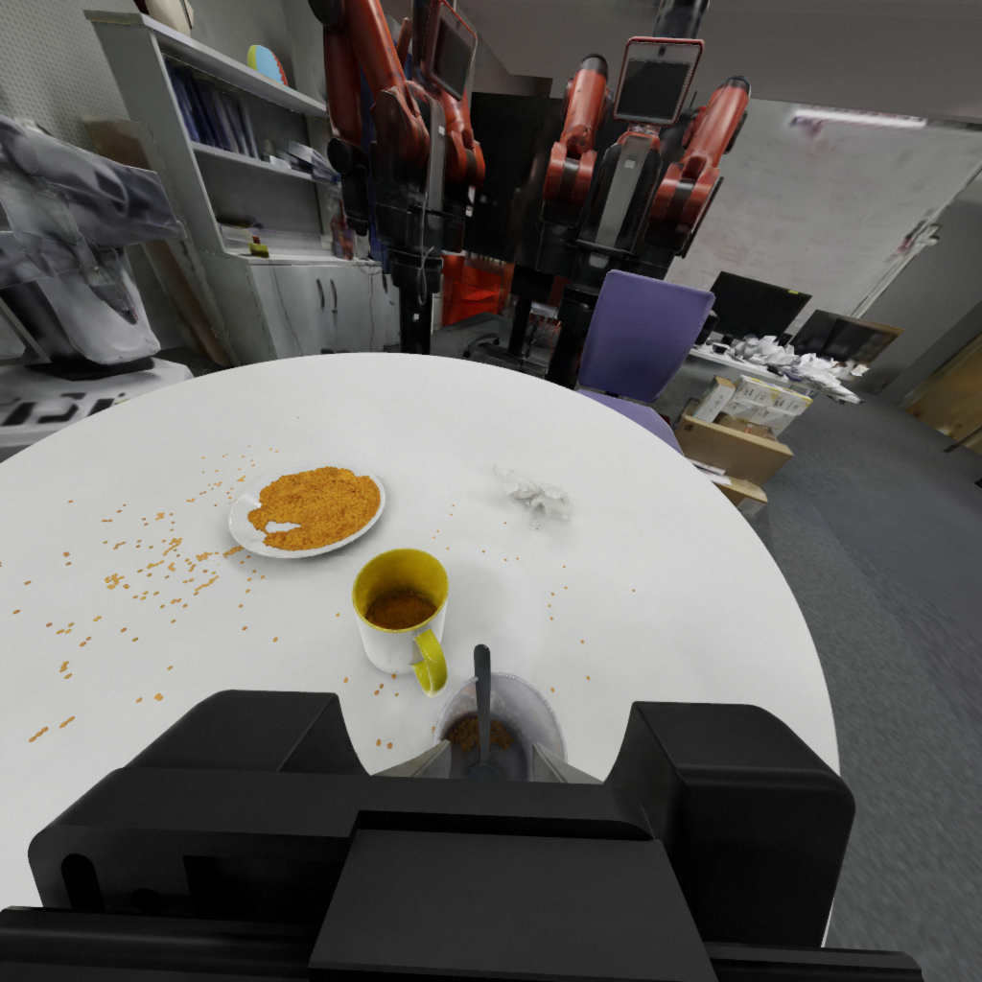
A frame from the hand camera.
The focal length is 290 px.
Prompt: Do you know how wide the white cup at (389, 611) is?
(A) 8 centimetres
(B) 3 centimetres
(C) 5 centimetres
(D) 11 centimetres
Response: A

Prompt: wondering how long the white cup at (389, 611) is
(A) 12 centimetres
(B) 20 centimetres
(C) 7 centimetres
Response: A

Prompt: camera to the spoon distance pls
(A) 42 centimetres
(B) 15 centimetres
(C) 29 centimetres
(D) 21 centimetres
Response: D

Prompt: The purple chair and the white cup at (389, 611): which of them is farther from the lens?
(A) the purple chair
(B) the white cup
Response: A

